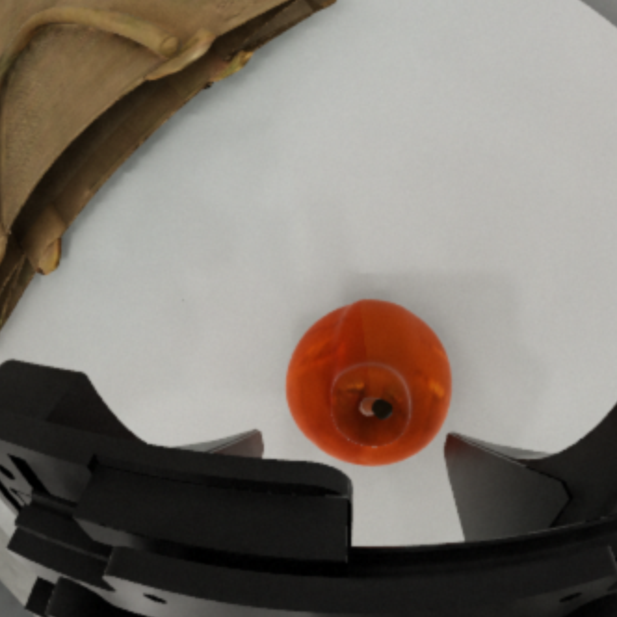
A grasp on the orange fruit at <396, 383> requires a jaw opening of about 7.5 cm.
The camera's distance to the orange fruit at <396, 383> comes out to 14.8 cm.
